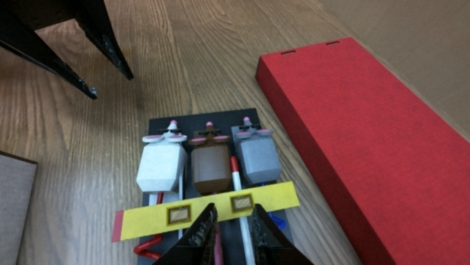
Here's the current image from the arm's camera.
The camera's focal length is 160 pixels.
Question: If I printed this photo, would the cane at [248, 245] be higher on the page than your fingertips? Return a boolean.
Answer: False.

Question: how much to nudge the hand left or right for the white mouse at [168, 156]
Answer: Something like 6.3 centimeters left.

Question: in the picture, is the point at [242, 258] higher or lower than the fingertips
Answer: The point at [242, 258] is lower in the picture.

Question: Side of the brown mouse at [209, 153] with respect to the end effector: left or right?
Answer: My answer: left.

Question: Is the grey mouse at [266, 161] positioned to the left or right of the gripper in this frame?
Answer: That's right.

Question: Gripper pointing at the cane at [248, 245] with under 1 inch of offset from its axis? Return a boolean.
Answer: false

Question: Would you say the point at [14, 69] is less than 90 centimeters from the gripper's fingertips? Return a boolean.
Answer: true

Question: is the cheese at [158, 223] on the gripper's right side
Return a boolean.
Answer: false

